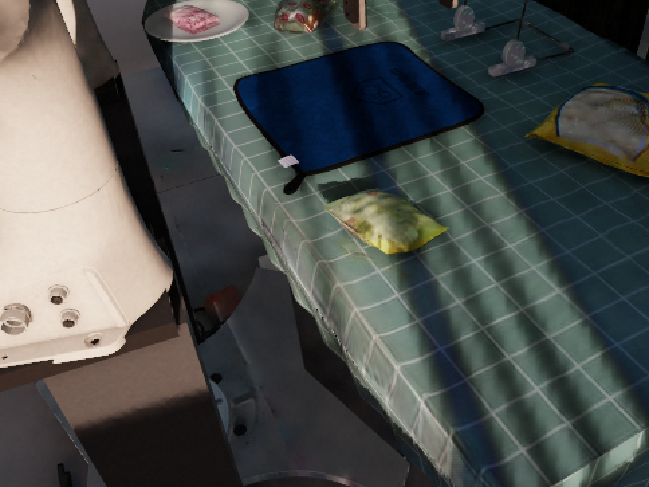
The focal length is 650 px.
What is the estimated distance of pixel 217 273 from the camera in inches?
66.39

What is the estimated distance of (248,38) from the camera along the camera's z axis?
3.739 ft

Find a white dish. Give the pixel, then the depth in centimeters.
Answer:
(239, 15), 120.2 centimeters

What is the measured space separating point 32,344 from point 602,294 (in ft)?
1.787

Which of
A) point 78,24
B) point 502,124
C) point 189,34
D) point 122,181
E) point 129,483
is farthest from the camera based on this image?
point 189,34

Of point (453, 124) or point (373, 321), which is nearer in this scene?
point (373, 321)

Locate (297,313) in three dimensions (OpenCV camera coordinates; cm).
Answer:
(-6.5, 16.6, 155.9)

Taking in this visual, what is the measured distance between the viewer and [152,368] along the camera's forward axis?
67.6cm

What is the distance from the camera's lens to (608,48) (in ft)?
3.310

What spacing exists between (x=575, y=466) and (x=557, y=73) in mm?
667

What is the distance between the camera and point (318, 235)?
732 millimetres

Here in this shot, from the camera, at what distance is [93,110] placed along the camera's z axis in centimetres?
54.1

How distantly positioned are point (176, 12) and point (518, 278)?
842 millimetres

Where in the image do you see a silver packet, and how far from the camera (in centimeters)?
(287,15), 112.0 centimeters

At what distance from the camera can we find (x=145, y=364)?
66.9cm

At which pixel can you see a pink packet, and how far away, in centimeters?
(177,16), 118.5 centimeters

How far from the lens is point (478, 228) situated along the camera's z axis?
720 mm

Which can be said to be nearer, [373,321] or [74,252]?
[74,252]

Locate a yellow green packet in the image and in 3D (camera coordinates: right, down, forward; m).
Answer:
(396, 213), at (0.078, -0.032, 0.709)

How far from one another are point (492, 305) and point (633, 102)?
36.7cm

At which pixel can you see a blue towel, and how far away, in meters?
[325,117], 0.915 meters

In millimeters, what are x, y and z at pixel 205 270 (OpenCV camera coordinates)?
(-304, 69, 1697)

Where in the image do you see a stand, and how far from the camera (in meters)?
[463, 23], 1.071 meters
